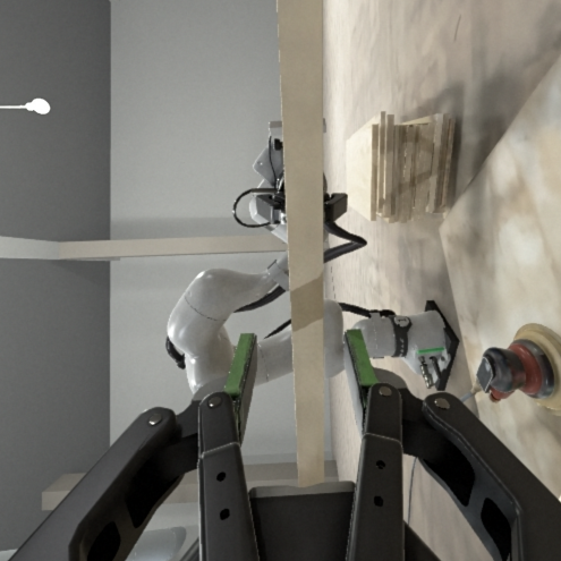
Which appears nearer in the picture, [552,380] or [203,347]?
[552,380]

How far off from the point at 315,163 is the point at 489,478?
0.128 metres

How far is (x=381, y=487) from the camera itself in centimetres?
7.8

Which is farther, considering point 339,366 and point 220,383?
point 339,366

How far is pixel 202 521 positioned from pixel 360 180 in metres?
0.893

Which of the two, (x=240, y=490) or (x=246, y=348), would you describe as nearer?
(x=240, y=490)

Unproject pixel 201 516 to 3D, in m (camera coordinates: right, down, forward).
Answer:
(-0.017, 0.055, 0.079)

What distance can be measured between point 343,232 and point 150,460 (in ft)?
1.441

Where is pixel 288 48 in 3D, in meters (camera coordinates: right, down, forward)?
(0.004, -0.099, 0.114)

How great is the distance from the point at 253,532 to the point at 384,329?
0.810 metres

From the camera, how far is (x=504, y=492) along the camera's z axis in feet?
0.252

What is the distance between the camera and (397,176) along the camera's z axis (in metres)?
0.705

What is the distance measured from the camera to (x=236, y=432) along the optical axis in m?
0.103

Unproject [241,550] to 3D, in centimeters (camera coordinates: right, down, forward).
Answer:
(-0.7, 5.7, 7.2)

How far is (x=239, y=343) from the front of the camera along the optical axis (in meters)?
0.147

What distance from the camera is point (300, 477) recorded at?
0.227 m

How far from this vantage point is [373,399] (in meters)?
0.107

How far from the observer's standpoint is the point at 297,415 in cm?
20.2

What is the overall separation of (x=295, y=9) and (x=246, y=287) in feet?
1.790

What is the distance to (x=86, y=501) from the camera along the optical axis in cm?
9.0

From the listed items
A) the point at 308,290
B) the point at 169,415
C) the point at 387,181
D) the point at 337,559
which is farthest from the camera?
the point at 387,181

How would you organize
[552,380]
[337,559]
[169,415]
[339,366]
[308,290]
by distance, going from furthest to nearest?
1. [339,366]
2. [552,380]
3. [308,290]
4. [169,415]
5. [337,559]

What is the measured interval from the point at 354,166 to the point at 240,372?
3.160 ft
